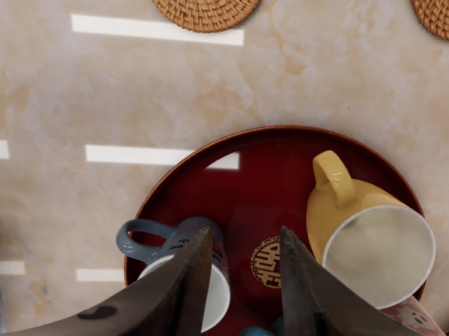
How far off is the yellow cup at [379, 240] from the hand's fingertips? (in metres) Return JSON.
Answer:
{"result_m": 0.175}
Please say distance from gripper finger tip until the surface at [78, 240]. (in metres) Return JSON.
Answer:
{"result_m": 0.241}
Sideways distance, fingertips to the surface at [444, 42]? (in metres) Return JSON. Use signs: + is right.
Answer:
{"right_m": 0.171}
How much approach distance remains between the fingertips and the surface at [444, 42]? (in metres) Return JSON.
Answer:
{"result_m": 0.193}
